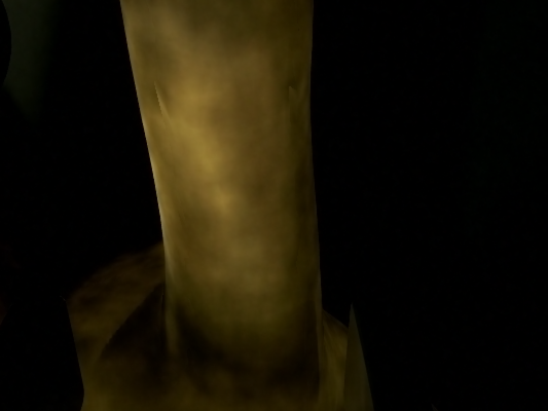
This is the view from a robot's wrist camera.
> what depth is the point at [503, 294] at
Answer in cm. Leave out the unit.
15.6
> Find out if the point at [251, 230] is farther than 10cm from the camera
nope
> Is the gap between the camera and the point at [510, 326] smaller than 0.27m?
yep
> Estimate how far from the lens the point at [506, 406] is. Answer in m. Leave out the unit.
0.158
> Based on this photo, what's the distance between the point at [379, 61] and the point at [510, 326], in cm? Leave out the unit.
8.3
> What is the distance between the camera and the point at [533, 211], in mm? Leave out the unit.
143
